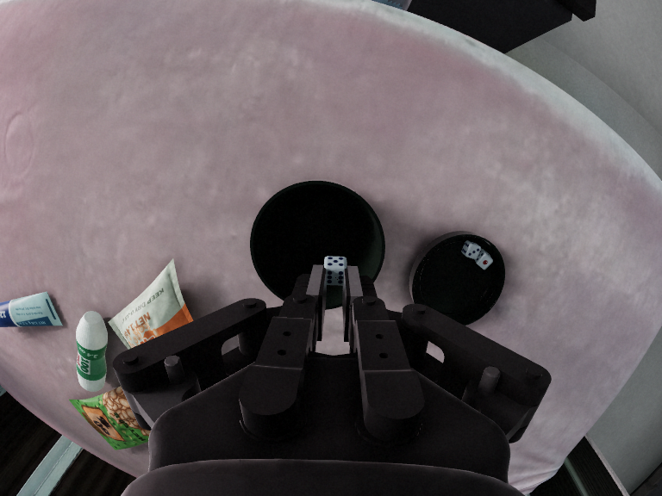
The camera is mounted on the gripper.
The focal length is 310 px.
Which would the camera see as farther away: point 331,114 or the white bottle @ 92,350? the white bottle @ 92,350
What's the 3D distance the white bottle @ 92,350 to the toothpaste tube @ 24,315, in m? 0.153 m
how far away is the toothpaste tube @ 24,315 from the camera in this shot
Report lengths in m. 0.263 m
